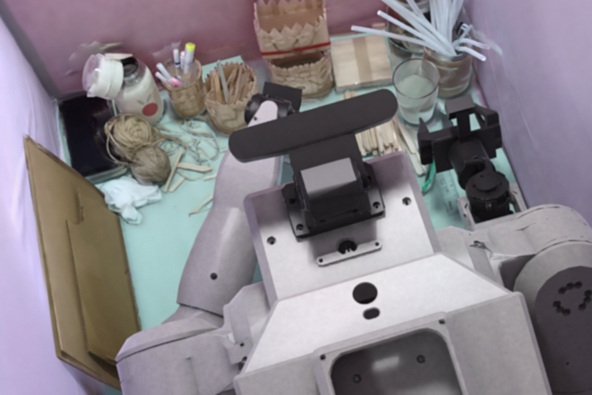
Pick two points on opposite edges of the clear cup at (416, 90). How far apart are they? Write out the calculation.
Actual size ≈ 7.9 cm
Edge pixels: (396, 96), (438, 85)
Size in pixels = √((438 - 396)² + (96 - 85)²) = 43 px
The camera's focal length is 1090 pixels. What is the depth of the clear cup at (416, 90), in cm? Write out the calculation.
Depth = focal length · actual size / size in pixels = 1090 · 7.9 / 43 = 200.3 cm
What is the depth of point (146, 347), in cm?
115.5
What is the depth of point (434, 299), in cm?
100.9
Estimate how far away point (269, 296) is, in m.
1.116
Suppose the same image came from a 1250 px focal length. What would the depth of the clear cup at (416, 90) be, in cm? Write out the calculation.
Depth = focal length · actual size / size in pixels = 1250 · 7.9 / 43 = 229.7 cm
